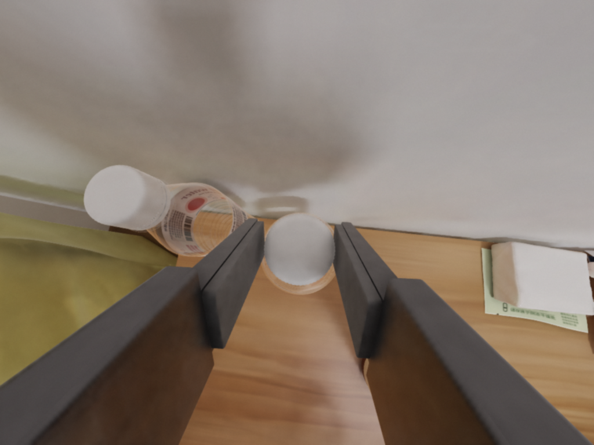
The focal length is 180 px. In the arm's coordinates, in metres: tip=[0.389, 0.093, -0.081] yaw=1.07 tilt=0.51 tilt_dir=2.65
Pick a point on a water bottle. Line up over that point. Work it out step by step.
Water bottle: pixel (194, 222)
Where the gripper would land: (299, 241)
Gap right in the picture ≈ -0.072 m
Gap up in the picture ≈ 0.011 m
Picture right, in the arm's axes = (cos(yaw), sin(yaw)) = (cos(1.07), sin(1.07)) = (0.480, 0.877)
Picture up, in the arm's axes = (-sin(yaw), cos(yaw)) = (-0.877, 0.480)
Move = gap right × picture right + gap up × picture up = -0.072 × (0.480, 0.877) + 0.011 × (-0.877, 0.480) = (-0.044, -0.058) m
Target = tip + move = (0.389, 0.093) + (-0.044, -0.058) = (0.345, 0.035) m
Distance to move = √((-0.044)² + (-0.058)²) = 0.073 m
Lined up to begin with (within 0.02 m)? 0.073 ≥ 0.02, so no
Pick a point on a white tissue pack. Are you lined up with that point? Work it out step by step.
White tissue pack: pixel (546, 280)
Where the gripper would land: (299, 241)
Gap right in the picture ≈ 0.324 m
Gap up in the picture ≈ -0.026 m
Picture right, in the arm's axes = (cos(yaw), sin(yaw)) = (cos(1.07), sin(1.07)) = (0.480, 0.877)
Picture up, in the arm's axes = (-sin(yaw), cos(yaw)) = (-0.877, 0.480)
Move = gap right × picture right + gap up × picture up = 0.324 × (0.480, 0.877) + (-0.026) × (-0.877, 0.480) = (0.178, 0.272) m
Target = tip + move = (0.389, 0.093) + (0.178, 0.272) = (0.567, 0.365) m
Distance to move = √(0.178² + 0.272²) = 0.325 m
Lined up (within 0.02 m)? 0.325 ≥ 0.02, so no
